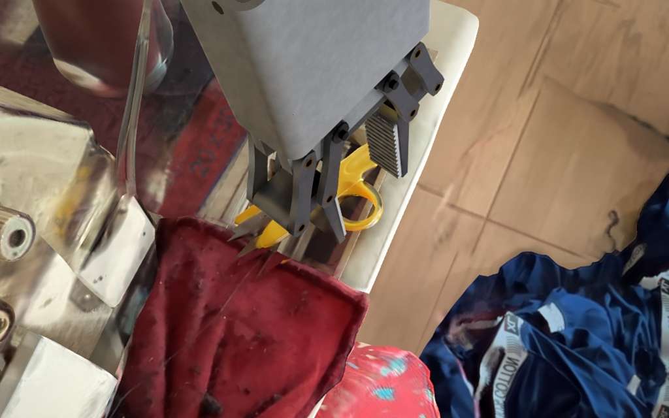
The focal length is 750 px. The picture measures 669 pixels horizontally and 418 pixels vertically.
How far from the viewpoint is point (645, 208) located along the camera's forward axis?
4.136 feet

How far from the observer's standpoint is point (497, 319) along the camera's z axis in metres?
1.080

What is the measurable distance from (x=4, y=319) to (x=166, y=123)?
245mm

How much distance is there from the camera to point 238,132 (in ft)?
1.563

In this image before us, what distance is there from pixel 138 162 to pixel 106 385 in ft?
0.473

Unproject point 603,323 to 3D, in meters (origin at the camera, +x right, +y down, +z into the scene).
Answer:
(0.378, 0.161, 1.057)

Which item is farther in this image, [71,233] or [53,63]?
[53,63]

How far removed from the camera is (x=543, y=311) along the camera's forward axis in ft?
3.473

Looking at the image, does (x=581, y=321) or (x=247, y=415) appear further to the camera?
(x=581, y=321)

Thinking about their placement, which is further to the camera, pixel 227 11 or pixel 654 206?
pixel 654 206

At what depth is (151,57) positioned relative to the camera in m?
0.470

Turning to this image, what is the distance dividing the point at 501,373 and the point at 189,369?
66.6 cm

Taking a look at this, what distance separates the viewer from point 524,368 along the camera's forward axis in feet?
3.302

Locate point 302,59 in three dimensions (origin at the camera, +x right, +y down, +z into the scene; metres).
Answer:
(-0.011, -0.054, 0.270)

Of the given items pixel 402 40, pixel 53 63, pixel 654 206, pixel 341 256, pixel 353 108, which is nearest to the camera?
pixel 402 40

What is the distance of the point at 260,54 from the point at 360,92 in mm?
78

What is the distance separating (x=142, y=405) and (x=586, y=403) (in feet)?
2.385

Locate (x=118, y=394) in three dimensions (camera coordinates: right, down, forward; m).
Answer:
(-0.115, 0.099, 0.402)

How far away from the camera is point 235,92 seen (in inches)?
11.62

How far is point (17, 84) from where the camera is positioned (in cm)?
49.3

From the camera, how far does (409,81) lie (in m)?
0.388

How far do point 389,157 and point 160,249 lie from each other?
0.144m

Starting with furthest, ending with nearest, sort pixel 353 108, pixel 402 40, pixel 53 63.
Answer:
pixel 53 63 > pixel 353 108 > pixel 402 40
